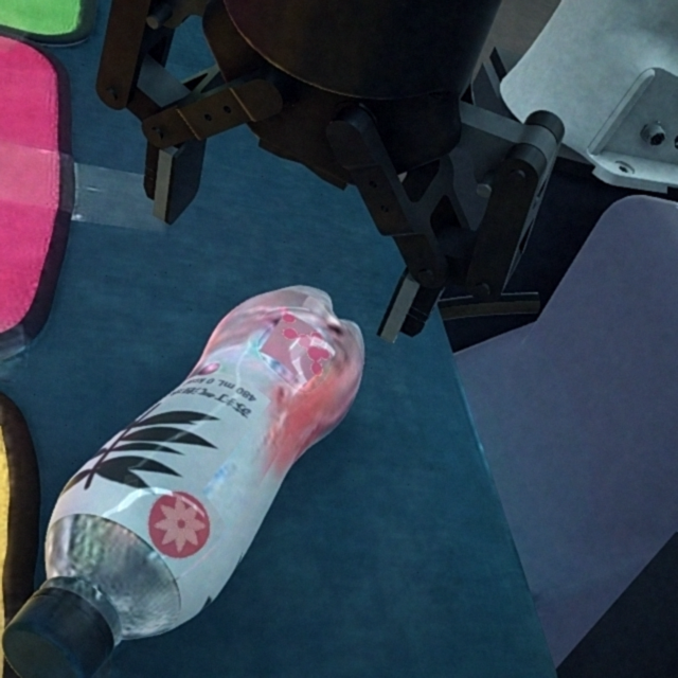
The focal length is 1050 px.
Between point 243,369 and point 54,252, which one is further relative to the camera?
point 54,252

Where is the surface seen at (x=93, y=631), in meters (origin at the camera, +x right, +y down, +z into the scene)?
(-0.076, 0.091, 0.326)

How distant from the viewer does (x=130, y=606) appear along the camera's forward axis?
1.118 ft

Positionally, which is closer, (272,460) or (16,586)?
(16,586)

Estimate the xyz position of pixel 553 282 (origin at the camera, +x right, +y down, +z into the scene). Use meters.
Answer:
(0.182, -0.048, 0.889)

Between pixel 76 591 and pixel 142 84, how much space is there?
0.17 m

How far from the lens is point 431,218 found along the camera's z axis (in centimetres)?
34.6

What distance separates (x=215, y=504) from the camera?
360 mm

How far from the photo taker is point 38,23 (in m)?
0.68

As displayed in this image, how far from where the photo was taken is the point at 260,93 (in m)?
0.30

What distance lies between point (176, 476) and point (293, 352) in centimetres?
9.2

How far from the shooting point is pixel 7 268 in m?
0.49

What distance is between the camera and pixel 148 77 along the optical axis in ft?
1.14

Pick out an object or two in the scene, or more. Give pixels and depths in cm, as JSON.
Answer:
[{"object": "drink bottle", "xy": [287, 349], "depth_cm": 42.9}]

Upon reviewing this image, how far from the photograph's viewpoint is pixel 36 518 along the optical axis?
1.303ft

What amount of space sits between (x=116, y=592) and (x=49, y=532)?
37 mm

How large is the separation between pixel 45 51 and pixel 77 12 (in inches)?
2.77

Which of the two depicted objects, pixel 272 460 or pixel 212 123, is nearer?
pixel 212 123
